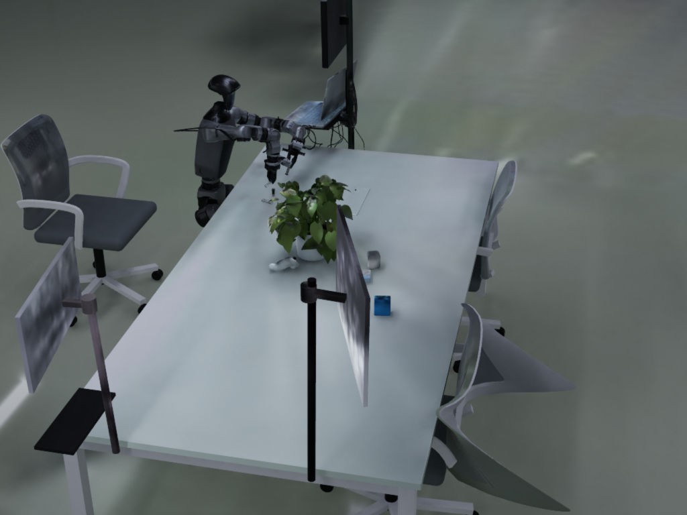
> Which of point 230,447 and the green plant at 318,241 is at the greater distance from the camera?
The green plant at 318,241 is further away.
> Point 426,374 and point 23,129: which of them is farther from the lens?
Point 23,129 is the farther one.
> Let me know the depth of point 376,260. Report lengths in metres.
Looks like 4.29 m.
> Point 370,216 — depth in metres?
Its depth is about 4.74 m.
